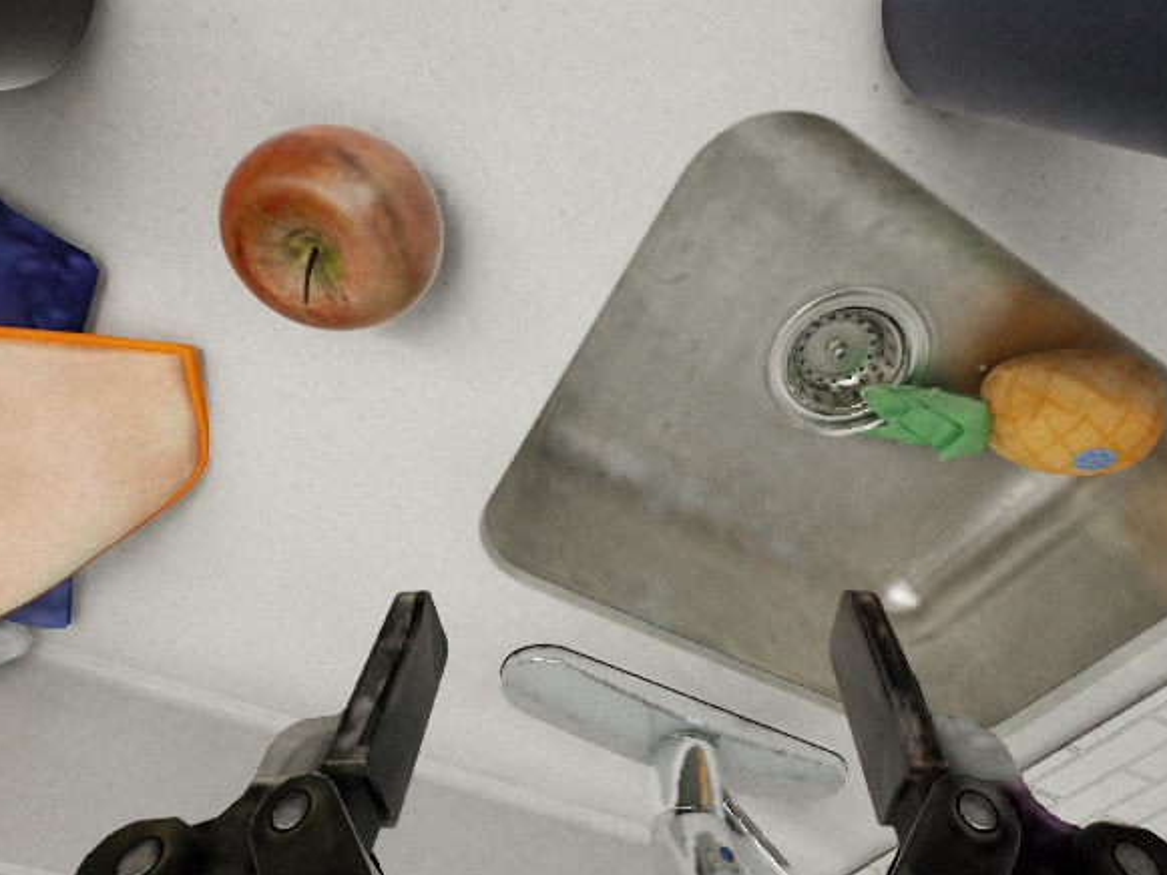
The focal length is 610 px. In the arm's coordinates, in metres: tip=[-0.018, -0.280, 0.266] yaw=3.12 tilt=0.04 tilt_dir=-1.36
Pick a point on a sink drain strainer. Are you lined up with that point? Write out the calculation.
Sink drain strainer: pixel (824, 364)
Spot straight below the gripper: (645, 240)
Offset right in the image: about 0.136 m
Offset up in the image: about -0.100 m
Image right, in the arm's axes = (cos(yaw), sin(yaw)) = (cos(3.12), sin(3.12)) = (-1.000, 0.022)
Image up, in the arm's axes = (-sin(yaw), cos(yaw)) = (-0.022, -1.000)
Move = offset right * image right + offset up * image up = 0.136 * (-1.000, 0.022) + (-0.100) * (-0.022, -1.000) = (-0.134, 0.103) m
New position = tip + move = (-0.018, -0.280) + (-0.134, 0.103) = (-0.152, -0.177) m
Length of the move = sqrt((-0.134)^2 + 0.103^2) = 0.169 m
Lined up (within 0.02 m)? 0.169 >= 0.02, so no
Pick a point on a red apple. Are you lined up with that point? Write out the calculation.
Red apple: pixel (320, 199)
Spot straight below the gripper: (645, 240)
Offset right in the image: about -0.092 m
Offset up in the image: about 0.067 m
Image right, in the arm's axes = (cos(yaw), sin(yaw)) = (cos(3.12), sin(3.12)) = (-1.000, 0.022)
Image up, in the arm's axes = (-sin(yaw), cos(yaw)) = (-0.022, -1.000)
Move = offset right * image right + offset up * image up = -0.092 * (-1.000, 0.022) + 0.067 * (-0.022, -1.000) = (0.091, -0.069) m
New position = tip + move = (-0.018, -0.280) + (0.091, -0.069) = (0.073, -0.349) m
Length of the move = sqrt(0.091^2 + (-0.069)^2) = 0.114 m
Lined up (within 0.02 m)? 0.114 >= 0.02, so no
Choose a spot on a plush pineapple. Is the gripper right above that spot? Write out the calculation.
Plush pineapple: pixel (1041, 424)
Spot straight below the gripper: (645, 240)
Offset right in the image: about 0.245 m
Offset up in the image: about -0.093 m
Image right, in the arm's axes = (cos(yaw), sin(yaw)) = (cos(3.12), sin(3.12)) = (-1.000, 0.022)
Image up, in the arm's axes = (-sin(yaw), cos(yaw)) = (-0.022, -1.000)
Move = offset right * image right + offset up * image up = 0.245 * (-1.000, 0.022) + (-0.093) * (-0.022, -1.000) = (-0.243, 0.098) m
New position = tip + move = (-0.018, -0.280) + (-0.243, 0.098) = (-0.261, -0.182) m
Length of the move = sqrt((-0.243)^2 + 0.098^2) = 0.262 m
Lined up (within 0.02 m)? 0.262 >= 0.02, so no
